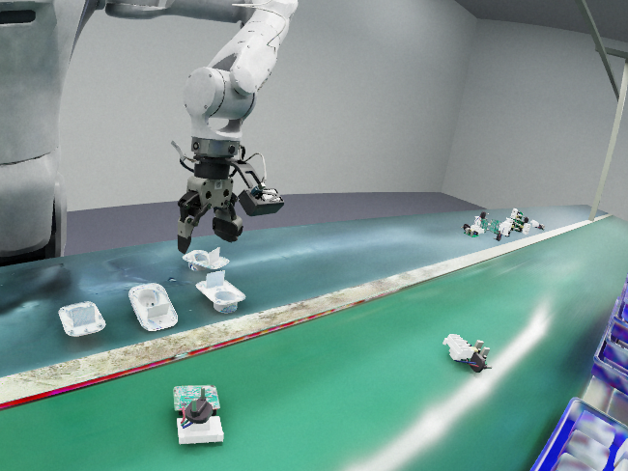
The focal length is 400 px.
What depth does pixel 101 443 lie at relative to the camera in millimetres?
314

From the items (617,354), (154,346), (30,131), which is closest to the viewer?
(154,346)

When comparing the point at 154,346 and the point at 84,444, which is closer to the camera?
the point at 84,444

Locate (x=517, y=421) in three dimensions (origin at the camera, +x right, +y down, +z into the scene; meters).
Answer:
(0.266, 0.238, 0.436)

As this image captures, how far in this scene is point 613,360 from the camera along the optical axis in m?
0.524

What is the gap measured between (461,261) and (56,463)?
990 mm

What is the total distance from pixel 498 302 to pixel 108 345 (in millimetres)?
755

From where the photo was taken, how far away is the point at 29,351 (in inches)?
15.98

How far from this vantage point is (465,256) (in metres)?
1.069

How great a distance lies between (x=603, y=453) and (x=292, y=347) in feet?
1.404

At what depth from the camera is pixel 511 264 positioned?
109.5cm

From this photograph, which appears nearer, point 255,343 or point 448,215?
point 255,343

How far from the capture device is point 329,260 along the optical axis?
87.4 centimetres

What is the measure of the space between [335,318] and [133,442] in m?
0.379

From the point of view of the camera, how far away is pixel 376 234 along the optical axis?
1.129 m

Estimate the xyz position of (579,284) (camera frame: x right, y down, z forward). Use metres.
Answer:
(0.822, 0.133, 1.049)

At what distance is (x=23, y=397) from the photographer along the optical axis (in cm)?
33.1
